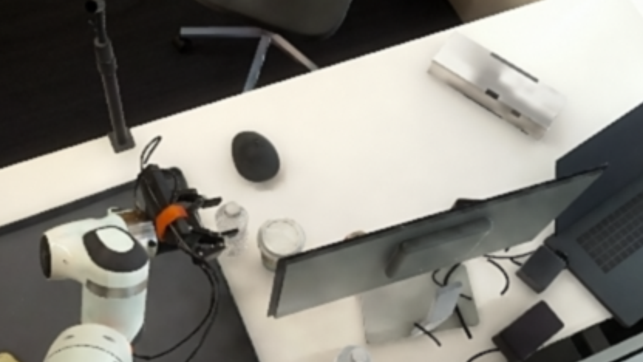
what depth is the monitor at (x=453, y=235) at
1.24 metres
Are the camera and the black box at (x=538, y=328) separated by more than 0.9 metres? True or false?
True
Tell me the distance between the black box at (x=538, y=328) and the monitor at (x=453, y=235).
0.41 metres
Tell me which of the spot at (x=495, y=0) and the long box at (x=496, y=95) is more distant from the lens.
The spot at (x=495, y=0)
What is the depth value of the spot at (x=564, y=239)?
1.67 metres
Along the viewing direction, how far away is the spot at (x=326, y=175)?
1.68 metres
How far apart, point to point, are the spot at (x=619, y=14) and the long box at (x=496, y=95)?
0.47 metres
